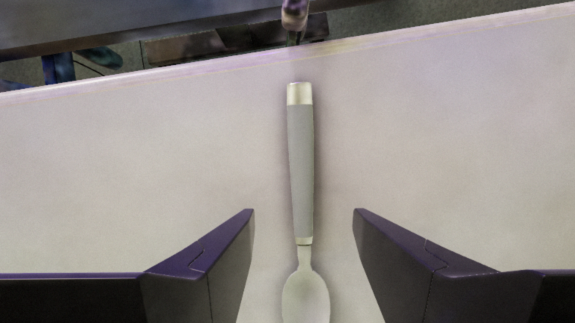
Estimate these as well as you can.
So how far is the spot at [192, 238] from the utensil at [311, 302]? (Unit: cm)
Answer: approximately 8.5 centimeters
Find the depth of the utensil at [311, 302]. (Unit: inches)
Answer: approximately 6.4 inches
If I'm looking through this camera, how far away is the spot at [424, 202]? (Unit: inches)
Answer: approximately 6.4 inches
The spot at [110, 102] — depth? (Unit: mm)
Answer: approximately 154 millimeters
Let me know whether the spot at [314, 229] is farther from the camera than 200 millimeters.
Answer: nope
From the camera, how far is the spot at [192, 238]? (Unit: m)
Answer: approximately 0.161 meters
